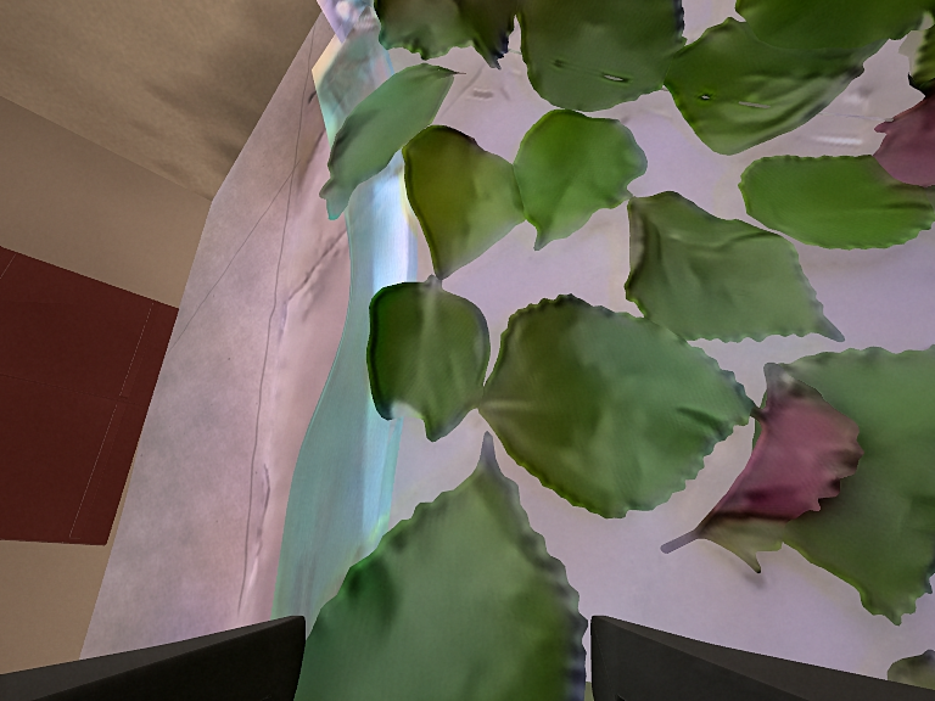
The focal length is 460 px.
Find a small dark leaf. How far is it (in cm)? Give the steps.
Position in the image: (420, 332)
Endpoints: (366, 357), (489, 357)
Apparent span = 489 - 366 = 123 px
Real span ≈ 4.3 cm
Depth = focal length × real span / apparent span = 460 × 4.3 / 123 = 16.1 cm
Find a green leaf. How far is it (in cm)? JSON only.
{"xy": [726, 265], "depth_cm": 17.2}
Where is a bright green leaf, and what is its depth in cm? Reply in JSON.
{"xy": [566, 151], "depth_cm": 21.8}
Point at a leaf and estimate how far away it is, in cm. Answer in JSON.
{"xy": [834, 450], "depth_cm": 12.7}
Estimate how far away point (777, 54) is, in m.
0.200
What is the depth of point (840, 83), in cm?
19.4
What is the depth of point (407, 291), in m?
0.162
